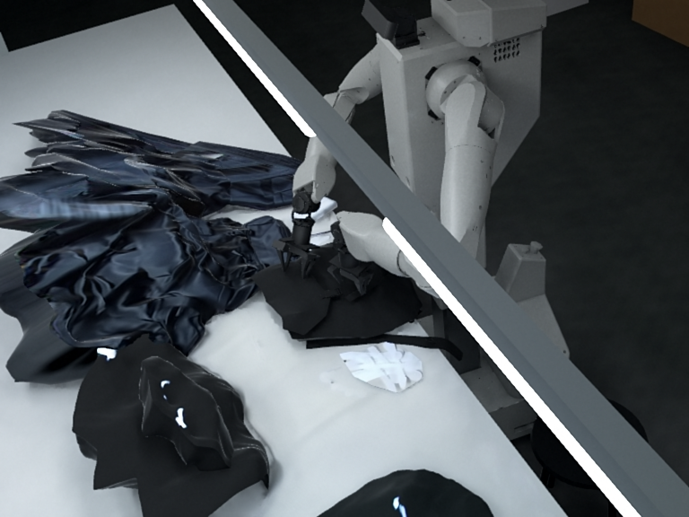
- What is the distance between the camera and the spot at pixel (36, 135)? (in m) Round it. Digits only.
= 3.2
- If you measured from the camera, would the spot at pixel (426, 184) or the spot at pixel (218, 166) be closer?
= spot at pixel (426, 184)
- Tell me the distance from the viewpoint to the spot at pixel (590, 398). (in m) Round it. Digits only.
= 0.7
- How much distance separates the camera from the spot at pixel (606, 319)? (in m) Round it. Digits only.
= 3.3
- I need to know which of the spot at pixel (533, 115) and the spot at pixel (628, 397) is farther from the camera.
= spot at pixel (628, 397)
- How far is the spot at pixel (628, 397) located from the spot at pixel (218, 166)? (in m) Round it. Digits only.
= 1.7
